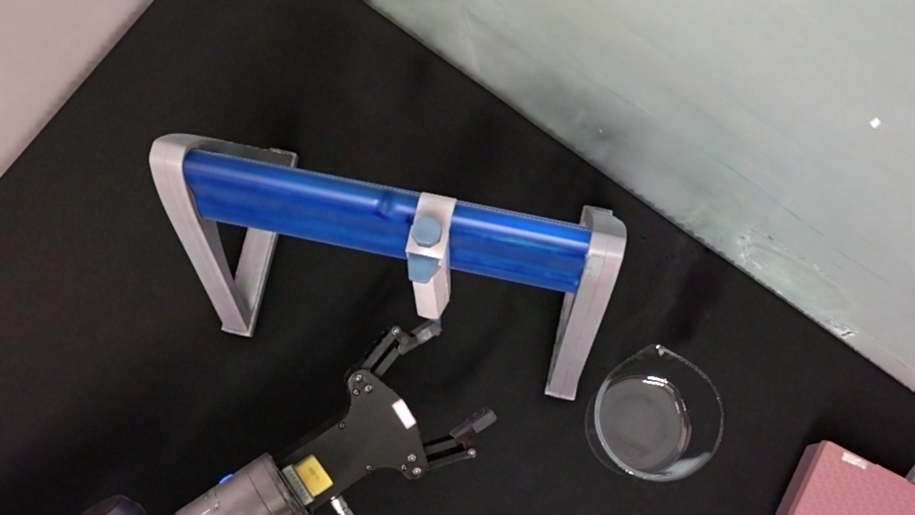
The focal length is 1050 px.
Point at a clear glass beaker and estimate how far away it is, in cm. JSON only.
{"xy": [632, 430], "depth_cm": 86.2}
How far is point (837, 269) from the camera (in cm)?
77.2
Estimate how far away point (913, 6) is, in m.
0.454
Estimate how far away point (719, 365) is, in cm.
89.3
